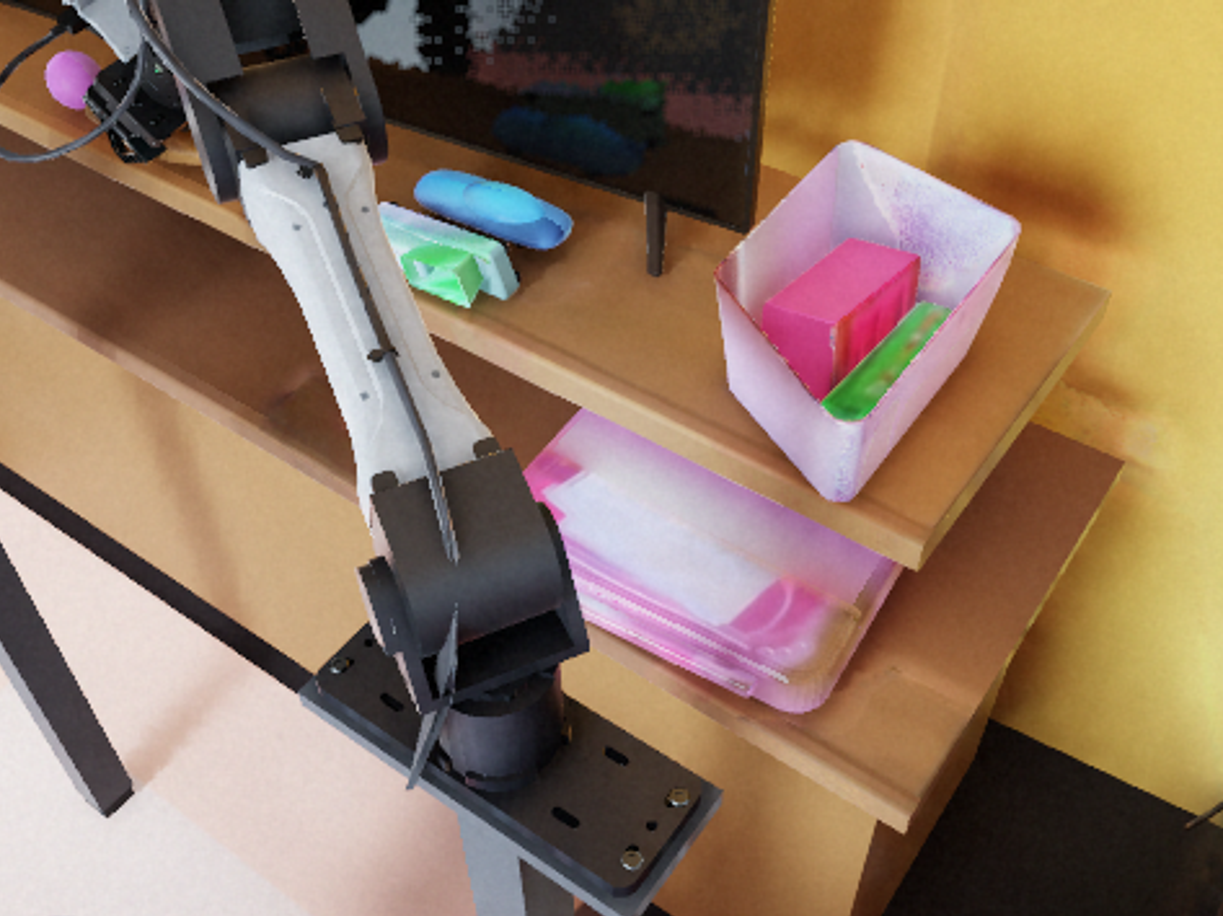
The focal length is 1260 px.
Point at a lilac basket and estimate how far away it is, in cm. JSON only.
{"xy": [839, 454], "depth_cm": 71.9}
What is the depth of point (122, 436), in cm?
134.0
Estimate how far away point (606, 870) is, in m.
0.570
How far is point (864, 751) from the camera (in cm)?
81.5
